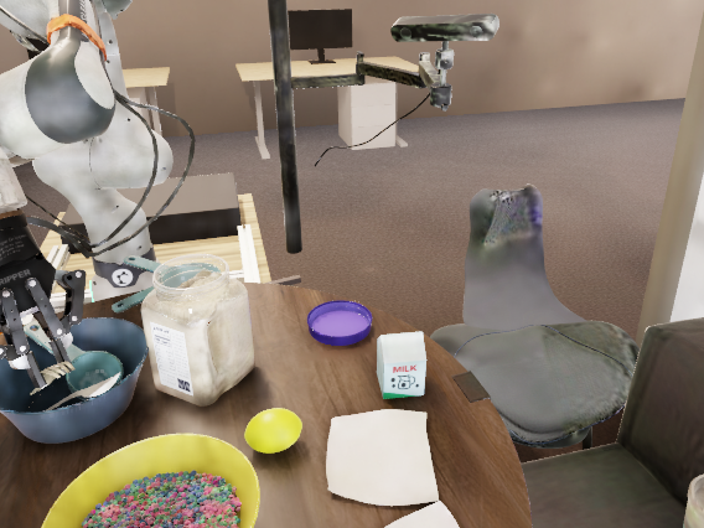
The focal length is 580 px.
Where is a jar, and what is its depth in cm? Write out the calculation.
Position in the image: (205, 305)
Edges: (188, 254), (207, 405)
Apparent size = √((207 − 188)² + (405 − 254)²) = 152 px
True size ≈ 18.3 cm
Depth = focal length × true size / apparent size = 580 × 18.3 / 152 = 69.8 cm
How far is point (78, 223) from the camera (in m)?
1.563
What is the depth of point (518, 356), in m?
1.769
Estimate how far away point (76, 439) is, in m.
0.639
